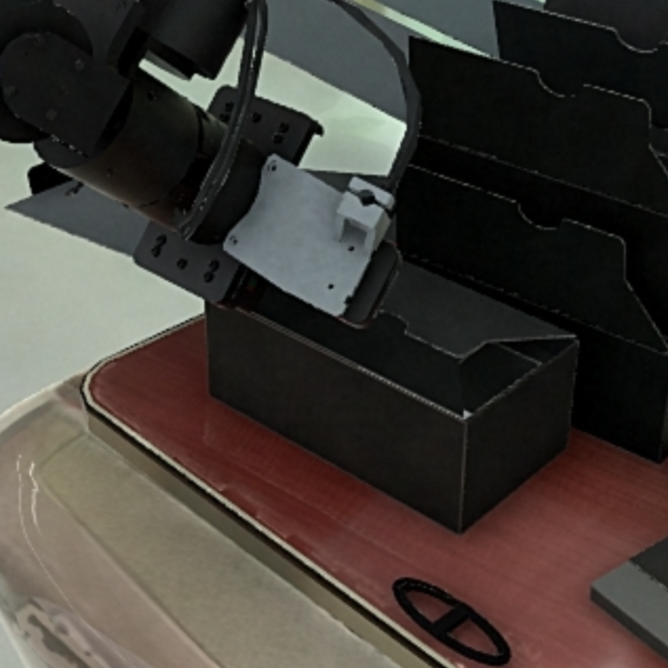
Q1. Need to know if the spot at [296, 232] is further from the camera than the spot at [121, 220]. Answer in JSON.
A1. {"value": false}

Q2. I want the one farther from the camera, the spot at [369, 178] or the spot at [462, 100]. Answer in JSON.
A2. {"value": "spot at [369, 178]"}

Q3. What's the range from the camera to the spot at [338, 306]? In meters, please. Answer in JSON.
A3. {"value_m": 0.636}

Q4. Estimate depth: the spot at [416, 485]. In meters, please. Answer in JSON.
A4. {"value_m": 0.684}

Q5. depth from camera for the spot at [218, 355]
In meters, please. Answer in JSON.
A5. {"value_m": 0.754}

